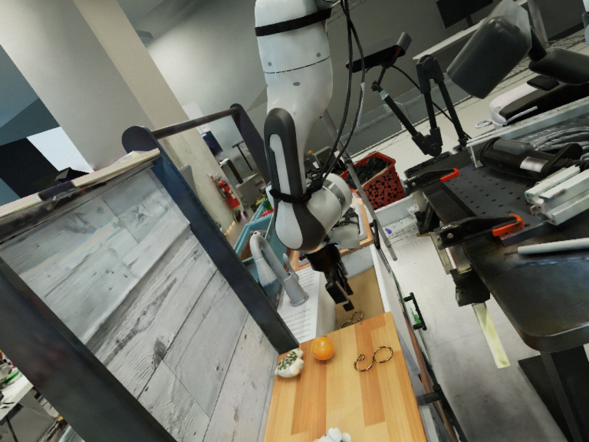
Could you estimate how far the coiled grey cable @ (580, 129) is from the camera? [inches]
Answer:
21.7 inches
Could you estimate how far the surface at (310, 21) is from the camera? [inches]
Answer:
19.0 inches
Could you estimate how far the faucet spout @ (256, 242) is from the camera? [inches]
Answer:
29.7 inches
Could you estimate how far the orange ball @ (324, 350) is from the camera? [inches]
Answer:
24.3 inches
